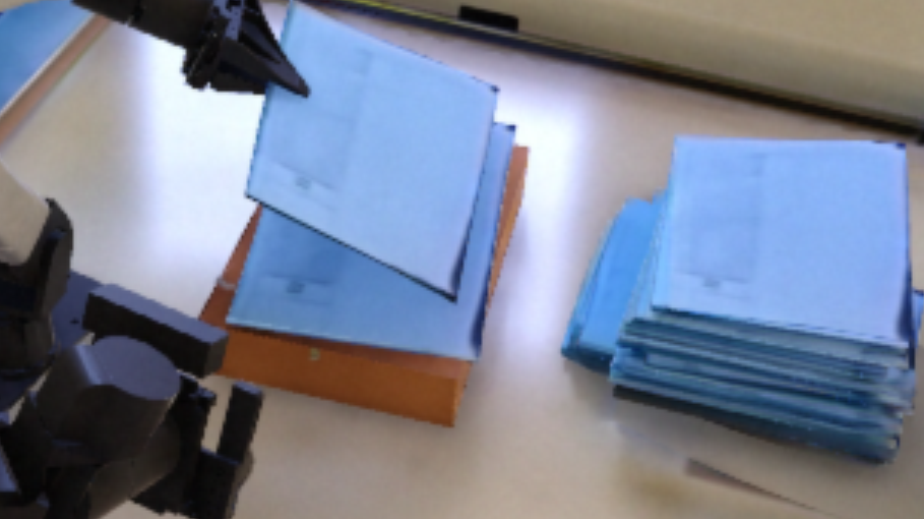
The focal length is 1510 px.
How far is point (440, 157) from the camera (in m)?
1.307
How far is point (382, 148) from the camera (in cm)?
127.8
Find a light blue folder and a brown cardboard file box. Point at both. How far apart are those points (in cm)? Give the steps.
Light blue folder: at (394, 151), depth ≈ 128.4 cm
Brown cardboard file box: at (300, 367), depth ≈ 123.6 cm
Difference in the image plane ≈ 19.2 cm
Depth difference = 128.4 − 123.6 = 4.8 cm
Total distance = √(difference in the image plane² + depth difference²) = √(19.2² + 4.8²) = 19.8 cm
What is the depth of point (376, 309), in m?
1.243
